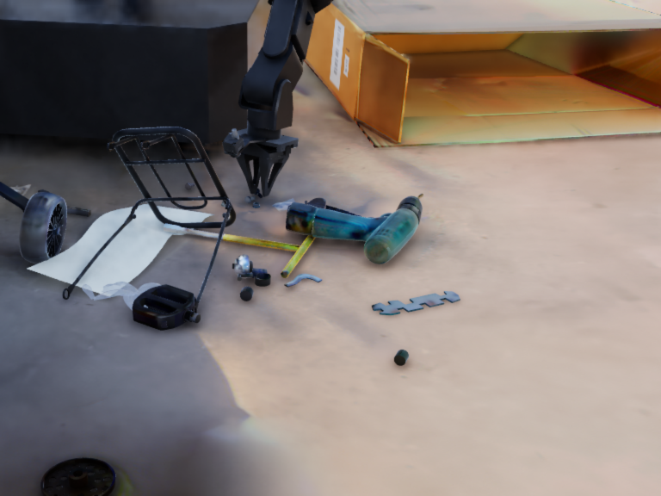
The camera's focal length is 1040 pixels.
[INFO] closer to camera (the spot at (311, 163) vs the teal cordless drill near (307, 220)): The teal cordless drill near (307, 220)
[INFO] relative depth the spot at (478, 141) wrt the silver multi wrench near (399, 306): 62cm
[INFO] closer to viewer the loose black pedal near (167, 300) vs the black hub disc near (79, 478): The black hub disc
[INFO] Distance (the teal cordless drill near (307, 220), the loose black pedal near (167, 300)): 30cm
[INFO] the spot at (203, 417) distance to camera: 119cm
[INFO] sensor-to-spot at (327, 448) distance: 115cm
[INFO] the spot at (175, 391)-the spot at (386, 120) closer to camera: The spot at (175, 391)
